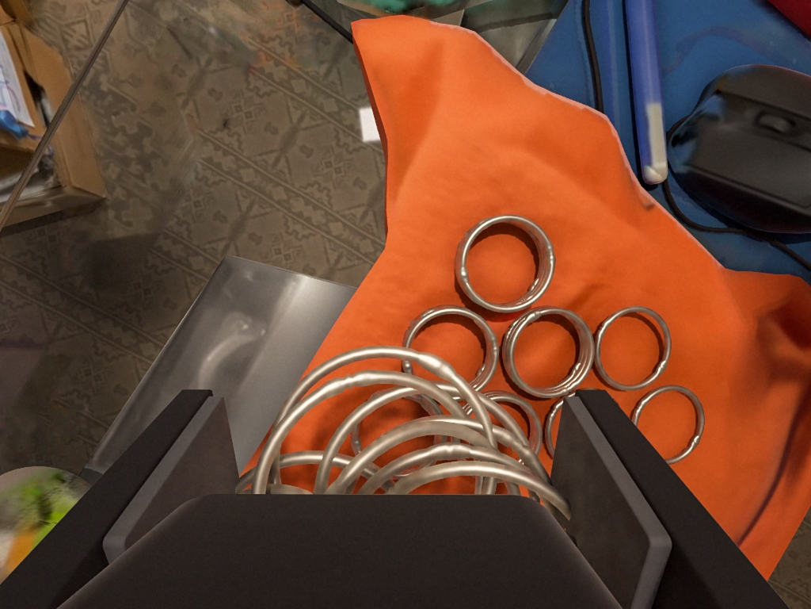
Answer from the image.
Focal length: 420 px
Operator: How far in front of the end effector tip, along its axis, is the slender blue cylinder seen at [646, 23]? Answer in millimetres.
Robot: 156 mm.
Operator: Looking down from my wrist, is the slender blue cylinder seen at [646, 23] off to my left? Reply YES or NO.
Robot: NO.
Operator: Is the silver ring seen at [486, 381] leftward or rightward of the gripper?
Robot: Right.
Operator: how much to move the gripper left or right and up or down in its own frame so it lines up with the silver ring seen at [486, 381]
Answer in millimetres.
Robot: 33 mm to the right, then 19 mm down.
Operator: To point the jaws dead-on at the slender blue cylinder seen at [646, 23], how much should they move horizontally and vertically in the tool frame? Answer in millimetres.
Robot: 117 mm to the right, then 114 mm up.
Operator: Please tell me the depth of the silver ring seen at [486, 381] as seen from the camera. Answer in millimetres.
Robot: 157 mm.
